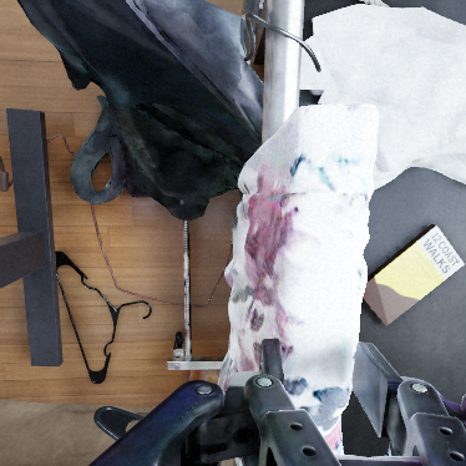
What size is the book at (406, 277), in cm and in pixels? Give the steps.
Physical span ~ 17.3 cm
Edges: (370, 306), (449, 243)
Span in pixels = sqrt((449 - 370)**2 + (306 - 243)**2) = 101 px
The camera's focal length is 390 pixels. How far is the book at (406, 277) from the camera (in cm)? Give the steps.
Distance = focal length * physical span / span in pixels = 390 * 17.3 / 101 = 66.8 cm
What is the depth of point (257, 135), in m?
0.396
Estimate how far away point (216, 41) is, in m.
0.273
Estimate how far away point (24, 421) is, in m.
1.084
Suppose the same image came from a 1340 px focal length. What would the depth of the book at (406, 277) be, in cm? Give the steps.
Distance = focal length * physical span / span in pixels = 1340 * 17.3 / 101 = 229.5 cm
